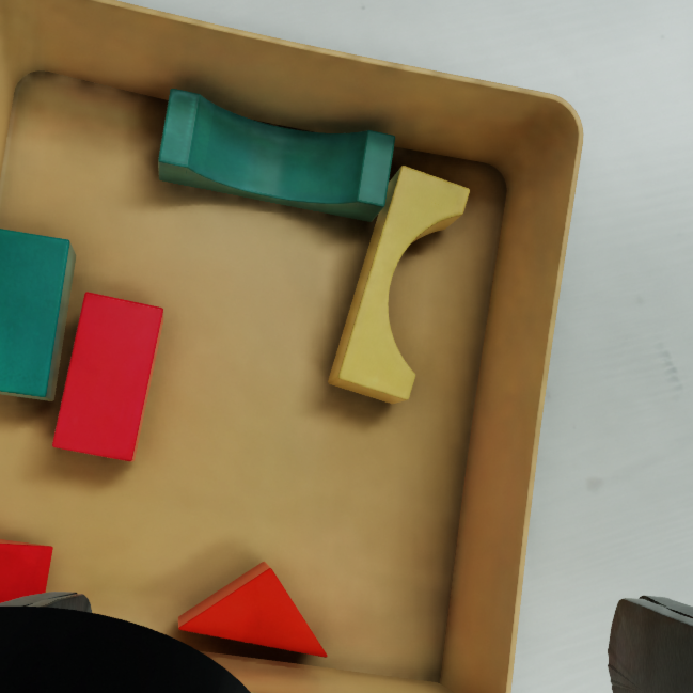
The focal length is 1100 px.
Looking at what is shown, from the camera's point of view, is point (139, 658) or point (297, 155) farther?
point (297, 155)

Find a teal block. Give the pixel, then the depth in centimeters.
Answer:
[298,164], 38.2 centimeters

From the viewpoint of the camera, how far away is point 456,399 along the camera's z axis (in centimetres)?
39.3

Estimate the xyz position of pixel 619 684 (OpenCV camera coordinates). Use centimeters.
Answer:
(3.5, 4.3, 13.7)

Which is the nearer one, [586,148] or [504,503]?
[504,503]

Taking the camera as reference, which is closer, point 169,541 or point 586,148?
point 169,541

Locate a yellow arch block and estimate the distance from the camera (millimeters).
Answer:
(366, 323), 364 millimeters

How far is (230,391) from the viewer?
380 mm

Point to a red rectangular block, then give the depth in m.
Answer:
(105,356), 0.349 m

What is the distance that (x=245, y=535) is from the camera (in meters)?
0.376

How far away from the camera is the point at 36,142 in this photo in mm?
379

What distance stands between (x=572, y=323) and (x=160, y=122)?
0.164 metres

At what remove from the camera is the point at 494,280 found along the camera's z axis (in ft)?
1.302

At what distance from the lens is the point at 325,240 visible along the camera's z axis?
391 mm

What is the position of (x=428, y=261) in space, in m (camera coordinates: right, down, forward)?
(0.030, -0.031, 0.396)

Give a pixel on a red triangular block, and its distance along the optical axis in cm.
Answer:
(262, 610), 34.8 cm

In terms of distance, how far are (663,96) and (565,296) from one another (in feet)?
0.285

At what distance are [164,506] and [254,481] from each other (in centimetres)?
3.1

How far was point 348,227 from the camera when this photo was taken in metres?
0.393

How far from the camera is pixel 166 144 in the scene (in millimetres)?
360

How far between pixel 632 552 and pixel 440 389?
3.71 inches
